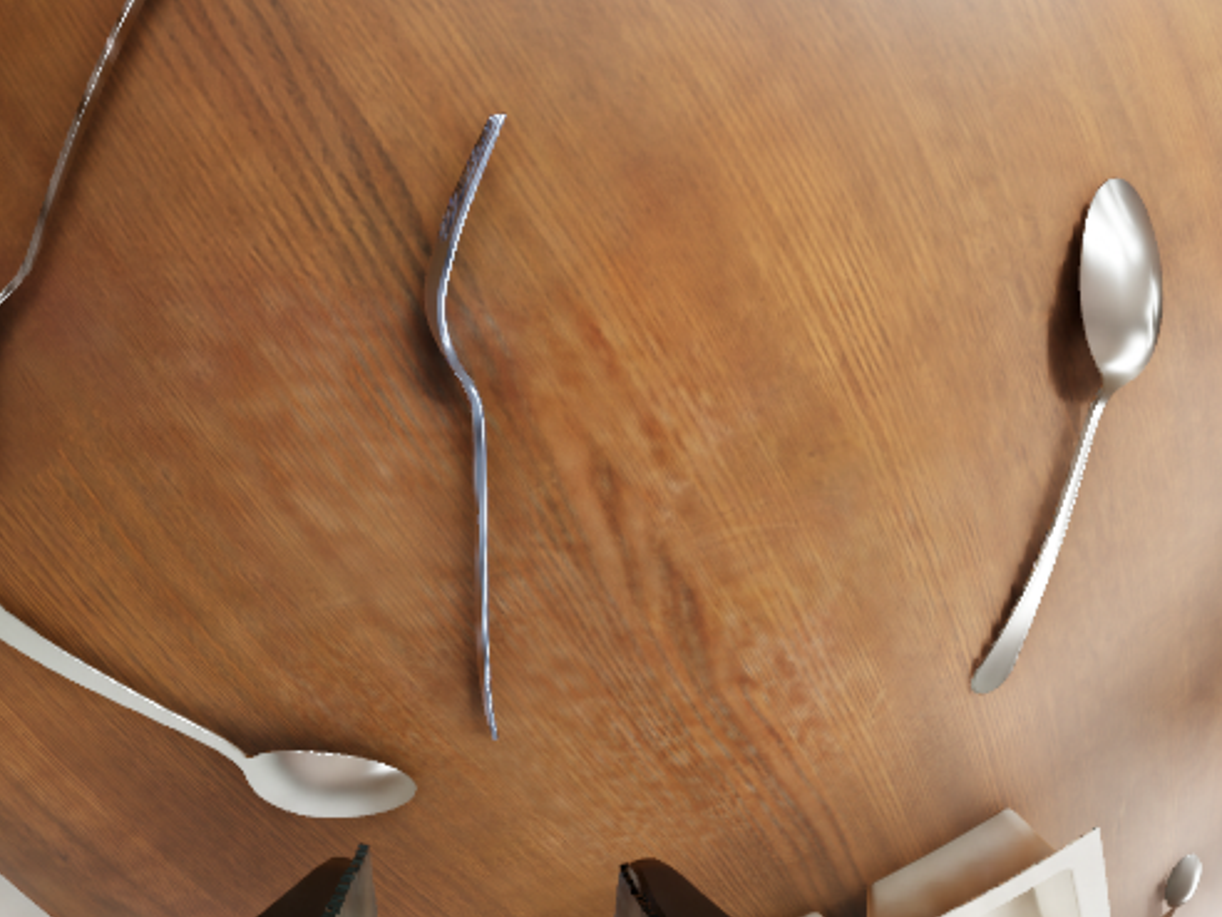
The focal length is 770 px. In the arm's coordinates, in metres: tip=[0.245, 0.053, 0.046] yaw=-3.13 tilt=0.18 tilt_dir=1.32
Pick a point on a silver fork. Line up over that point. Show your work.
Silver fork: at (438, 257)
Going straight down, the gripper lands at: (522, 463)
Offset right in the image: about -0.020 m
Offset up in the image: about 0.061 m
Image right, in the arm's axes = (cos(yaw), sin(yaw)) = (cos(-3.13), sin(-3.13)) = (-1.000, -0.012)
Image up, in the arm's axes = (-sin(yaw), cos(yaw)) = (0.012, -1.000)
Move = offset right * image right + offset up * image up = -0.020 * (-1.000, -0.012) + 0.061 * (0.012, -1.000) = (0.021, -0.061) m
New position = tip + move = (0.245, 0.053) + (0.021, -0.061) = (0.266, -0.008) m
Length of the move = sqrt(0.021^2 + (-0.061)^2) = 0.065 m
Lined up before moving (within 0.02 m)? 0.065 >= 0.02, so no
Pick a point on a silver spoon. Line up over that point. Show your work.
Silver spoon: at (1121, 329)
Going straight down, the gripper lands at: (522, 463)
Offset right in the image: about 0.181 m
Offset up in the image: about 0.050 m
Image right, in the arm's axes = (cos(yaw), sin(yaw)) = (cos(-3.13), sin(-3.13)) = (-1.000, -0.012)
Image up, in the arm's axes = (-sin(yaw), cos(yaw)) = (0.012, -1.000)
Move = offset right * image right + offset up * image up = 0.181 * (-1.000, -0.012) + 0.050 * (0.012, -1.000) = (-0.180, -0.052) m
New position = tip + move = (0.245, 0.053) + (-0.180, -0.052) = (0.065, 0.001) m
Length of the move = sqrt((-0.180)^2 + (-0.052)^2) = 0.187 m
Lined up before moving (within 0.02 m)? 0.187 >= 0.02, so no
